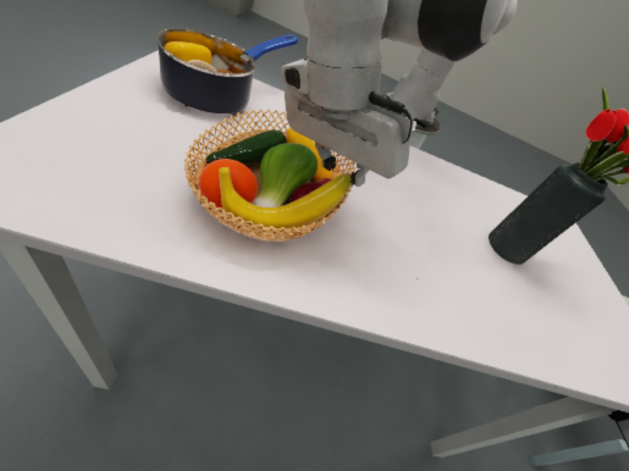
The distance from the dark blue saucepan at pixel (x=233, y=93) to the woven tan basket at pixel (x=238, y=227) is thirty-two centimetres.
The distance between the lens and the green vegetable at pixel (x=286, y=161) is fifty centimetres.
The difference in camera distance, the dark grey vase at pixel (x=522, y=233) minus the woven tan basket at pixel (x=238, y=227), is thirteen centimetres.
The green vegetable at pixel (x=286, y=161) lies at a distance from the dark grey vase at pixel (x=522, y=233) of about forty-seven centimetres.
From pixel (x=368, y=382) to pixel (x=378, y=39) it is one hundred twelve centimetres.
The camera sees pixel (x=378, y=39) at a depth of thirty-two centimetres.
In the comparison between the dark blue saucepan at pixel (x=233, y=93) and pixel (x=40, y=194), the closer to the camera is pixel (x=40, y=194).
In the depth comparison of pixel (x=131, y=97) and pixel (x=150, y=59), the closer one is pixel (x=131, y=97).
